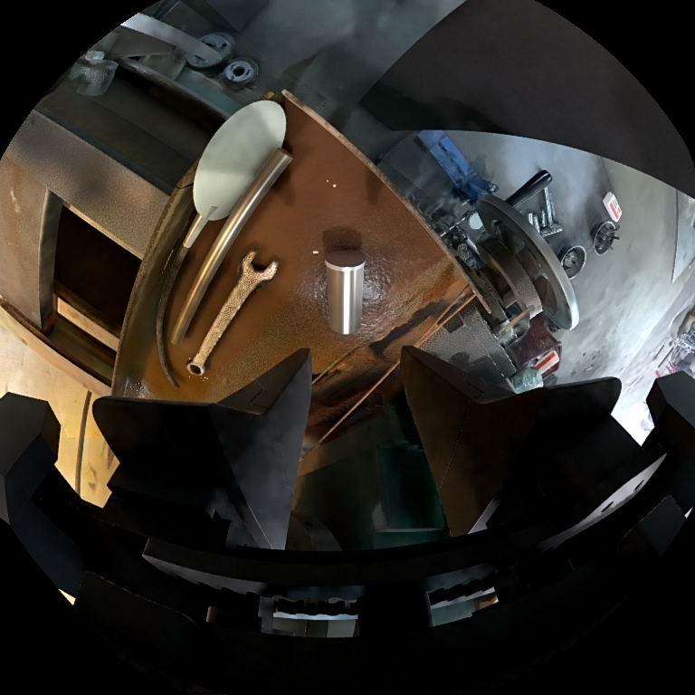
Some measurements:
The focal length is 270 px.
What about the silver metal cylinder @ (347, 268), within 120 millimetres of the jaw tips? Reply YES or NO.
YES
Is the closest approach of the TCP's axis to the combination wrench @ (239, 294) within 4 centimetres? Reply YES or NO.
NO
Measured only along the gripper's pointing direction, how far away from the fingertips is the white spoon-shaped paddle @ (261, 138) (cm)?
The forward distance from the fingertips along the tool axis to the white spoon-shaped paddle @ (261, 138) is 2.2 centimetres.
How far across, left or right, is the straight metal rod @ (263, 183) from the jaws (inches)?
The side-to-side move that centers the gripper on the straight metal rod @ (263, 183) is 1.6 inches to the left.
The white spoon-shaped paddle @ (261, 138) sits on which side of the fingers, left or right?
To grasp the white spoon-shaped paddle @ (261, 138), the jaws have to slide left.
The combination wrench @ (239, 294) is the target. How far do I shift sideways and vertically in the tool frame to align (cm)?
The in-plane displacement from the gripper axis to the combination wrench @ (239, 294) amounts to 6.7 centimetres to the left and 1.4 centimetres up.
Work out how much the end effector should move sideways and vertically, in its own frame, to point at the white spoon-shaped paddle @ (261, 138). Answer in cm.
Aligning the claw with the white spoon-shaped paddle @ (261, 138) in the end effector's frame takes 3.9 centimetres to the left and 9.4 centimetres up.
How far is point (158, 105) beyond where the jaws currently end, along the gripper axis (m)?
Along the tool axis, point (158, 105) sits beyond the tool tip by 0.231 metres.
